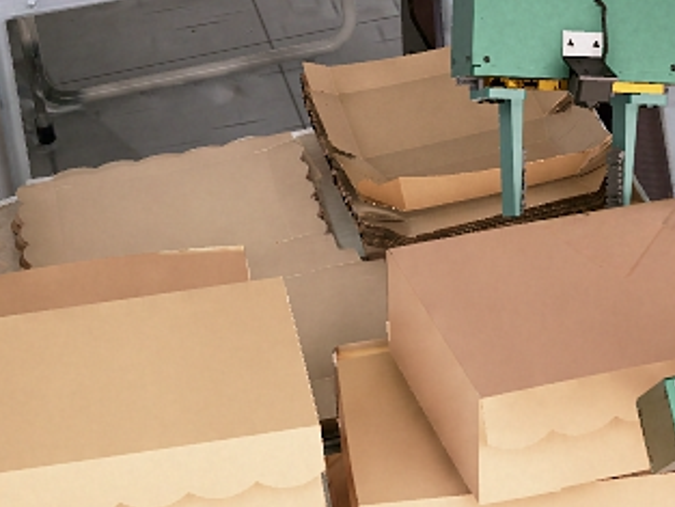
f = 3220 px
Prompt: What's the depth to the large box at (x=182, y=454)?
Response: 1.87 meters

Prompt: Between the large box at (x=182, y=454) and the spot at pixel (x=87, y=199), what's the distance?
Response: 1.18 meters

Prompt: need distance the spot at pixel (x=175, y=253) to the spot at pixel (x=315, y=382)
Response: 0.27 meters

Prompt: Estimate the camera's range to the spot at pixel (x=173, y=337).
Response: 1.99 meters

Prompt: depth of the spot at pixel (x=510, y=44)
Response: 2.07 meters

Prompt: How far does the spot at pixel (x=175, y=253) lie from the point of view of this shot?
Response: 2.41 meters

